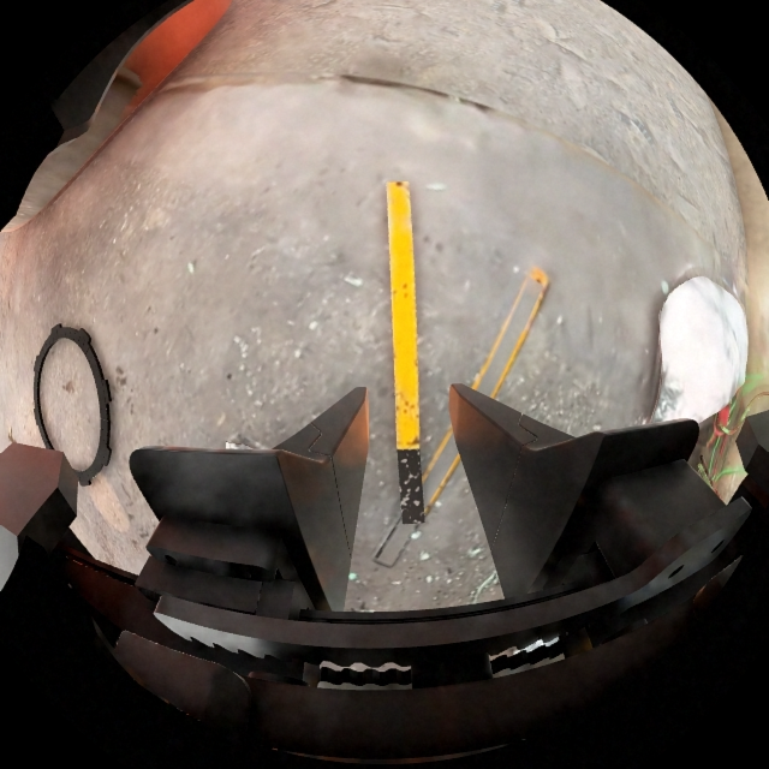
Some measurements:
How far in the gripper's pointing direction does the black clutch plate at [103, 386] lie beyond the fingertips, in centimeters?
3.5 centimeters forward.
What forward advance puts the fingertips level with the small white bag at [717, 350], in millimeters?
Something like 20 millimeters.
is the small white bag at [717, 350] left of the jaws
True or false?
false
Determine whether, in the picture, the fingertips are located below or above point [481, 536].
The fingertips appear above point [481, 536] in the picture.
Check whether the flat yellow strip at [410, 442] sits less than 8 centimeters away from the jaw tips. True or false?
true
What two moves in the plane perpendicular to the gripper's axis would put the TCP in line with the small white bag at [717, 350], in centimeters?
The sideways and vertical offset from the gripper's axis to the small white bag at [717, 350] is 21.0 centimeters to the right and 2.0 centimeters up.
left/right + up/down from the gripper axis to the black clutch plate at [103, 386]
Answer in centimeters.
Move the gripper 18.6 centimeters to the left and 1.1 centimeters down.
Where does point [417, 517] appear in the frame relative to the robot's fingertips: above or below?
Point [417, 517] appears below the robot's fingertips in the frame.
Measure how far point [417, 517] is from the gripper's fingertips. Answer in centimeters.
7.7 centimeters away.
